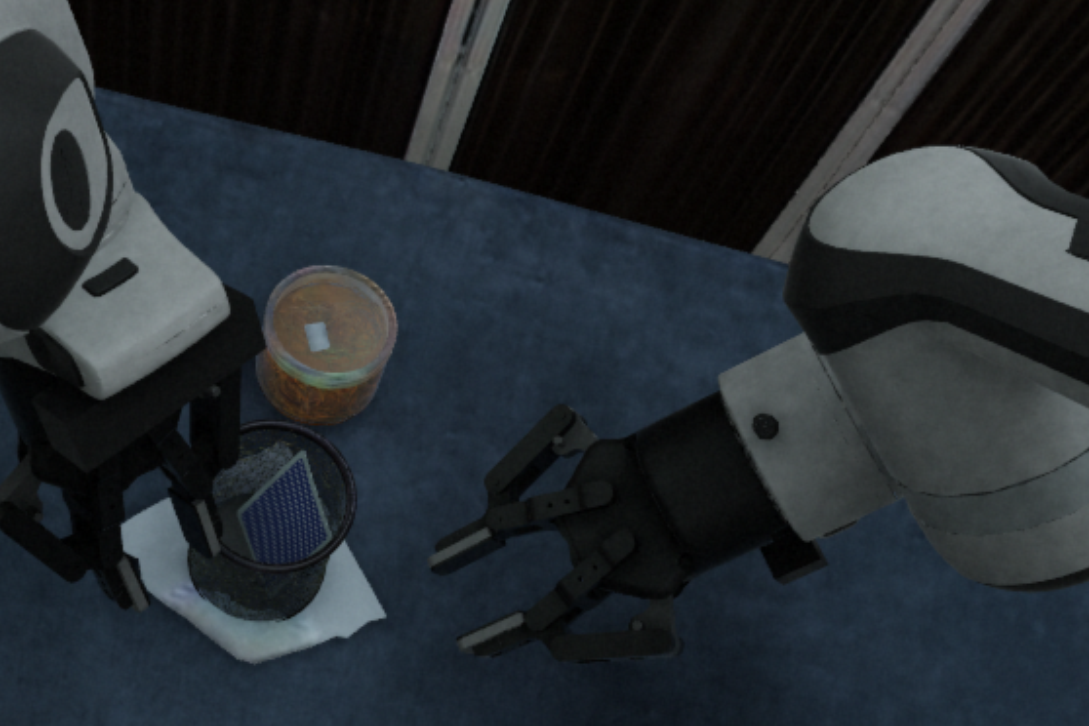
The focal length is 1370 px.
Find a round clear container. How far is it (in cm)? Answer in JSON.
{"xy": [344, 406], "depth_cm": 84.5}
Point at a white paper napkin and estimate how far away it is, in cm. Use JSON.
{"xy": [342, 605], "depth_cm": 80.4}
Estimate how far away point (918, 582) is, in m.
0.885
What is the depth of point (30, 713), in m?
0.745
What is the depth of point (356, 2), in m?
1.169
